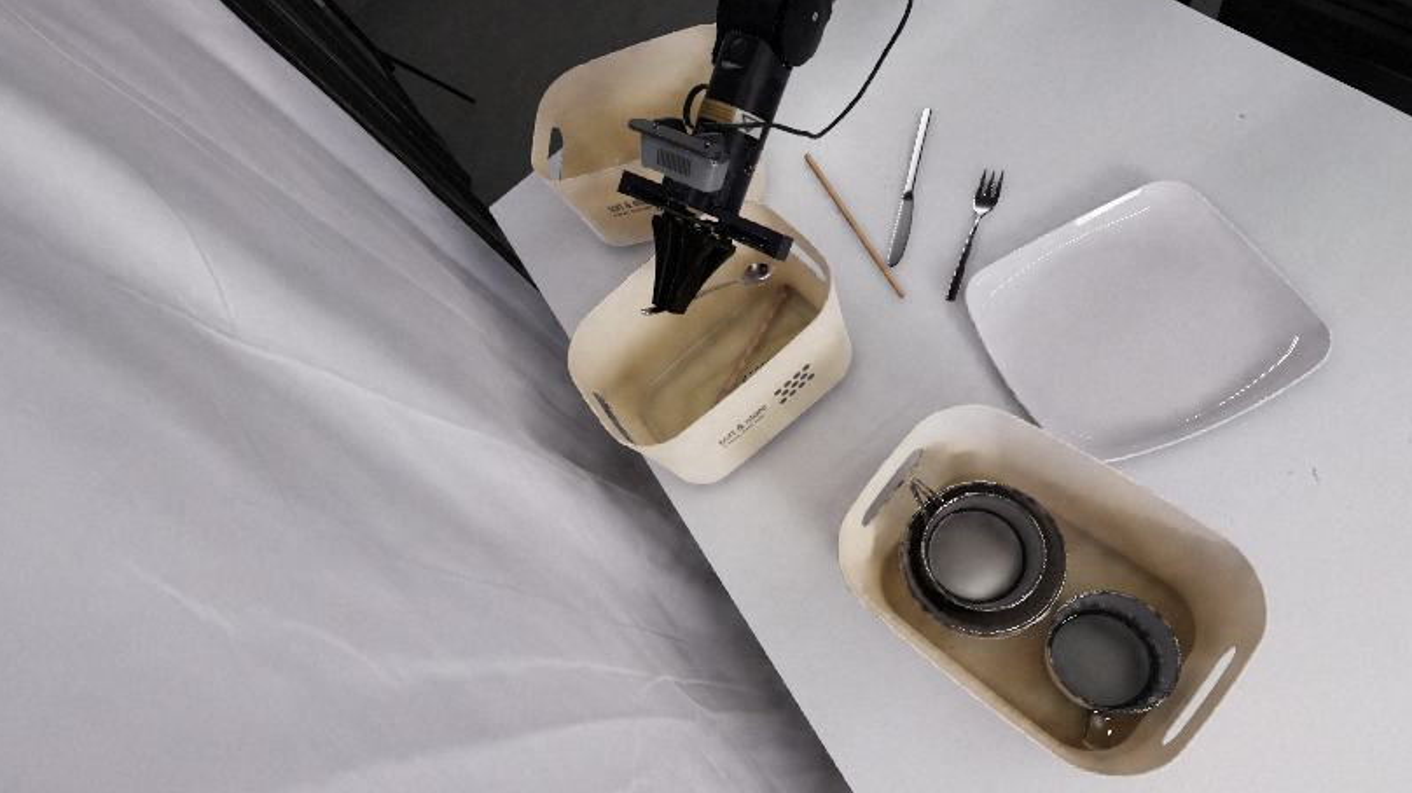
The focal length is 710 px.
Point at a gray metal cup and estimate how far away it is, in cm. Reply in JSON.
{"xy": [1129, 668], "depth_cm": 55.4}
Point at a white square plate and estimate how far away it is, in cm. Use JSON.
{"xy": [1199, 346], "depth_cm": 62.1}
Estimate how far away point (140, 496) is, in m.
0.262
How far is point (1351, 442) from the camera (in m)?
0.561
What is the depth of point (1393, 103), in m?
0.894
